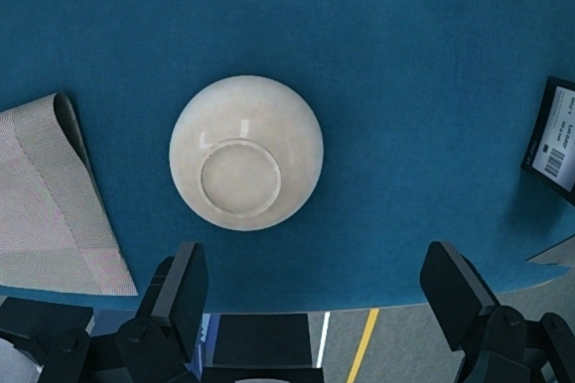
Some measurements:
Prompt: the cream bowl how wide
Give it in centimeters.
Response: 10.0

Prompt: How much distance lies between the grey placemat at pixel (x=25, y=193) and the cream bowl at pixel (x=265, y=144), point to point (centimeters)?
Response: 25.6

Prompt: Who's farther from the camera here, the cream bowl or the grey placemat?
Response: grey placemat

